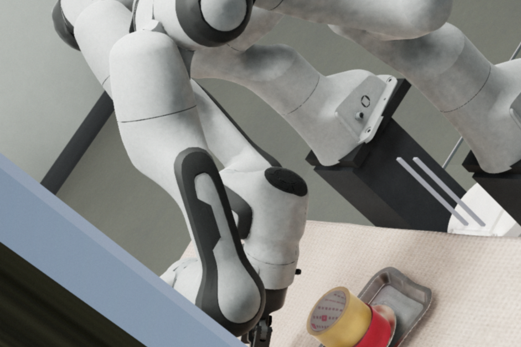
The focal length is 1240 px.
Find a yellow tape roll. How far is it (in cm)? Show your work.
Position in the image: (347, 314)
Edge pixels: (320, 343), (357, 297)
Span in pixels = sqrt((357 - 320)^2 + (343 - 297)^2) = 59 px
Actual span ≈ 9.3 cm
Distance from the camera = focal length * actual span / span in pixels = 1240 * 9.3 / 59 = 195.5 cm
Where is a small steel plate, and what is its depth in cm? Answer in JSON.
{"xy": [388, 315], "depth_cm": 200.2}
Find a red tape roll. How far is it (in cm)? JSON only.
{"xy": [371, 338], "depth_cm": 194.5}
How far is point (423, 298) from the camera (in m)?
1.964
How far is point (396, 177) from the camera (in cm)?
244.8
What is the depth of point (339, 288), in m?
1.967
